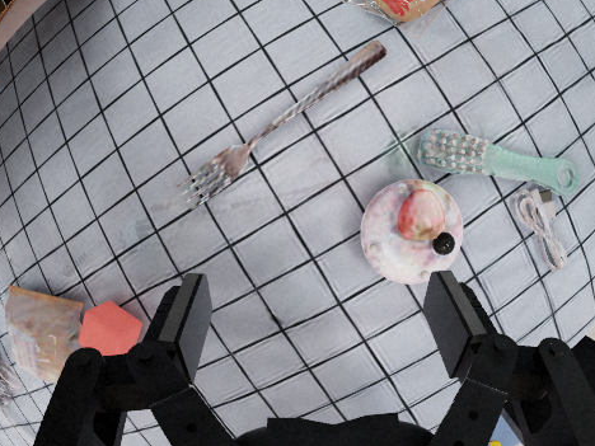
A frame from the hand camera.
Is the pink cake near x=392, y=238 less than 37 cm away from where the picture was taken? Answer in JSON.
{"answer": true}
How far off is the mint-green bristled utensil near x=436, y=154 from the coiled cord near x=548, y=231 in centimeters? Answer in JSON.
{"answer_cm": 10.9}
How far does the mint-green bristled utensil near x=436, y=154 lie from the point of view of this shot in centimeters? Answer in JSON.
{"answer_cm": 22.3}
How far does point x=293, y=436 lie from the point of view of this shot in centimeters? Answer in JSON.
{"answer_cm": 7.1}
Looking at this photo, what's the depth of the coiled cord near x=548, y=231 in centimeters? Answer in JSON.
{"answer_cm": 21.8}
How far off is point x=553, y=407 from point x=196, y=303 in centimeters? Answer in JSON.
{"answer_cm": 11.5}
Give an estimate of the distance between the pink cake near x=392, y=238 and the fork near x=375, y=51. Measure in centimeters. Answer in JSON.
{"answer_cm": 13.4}
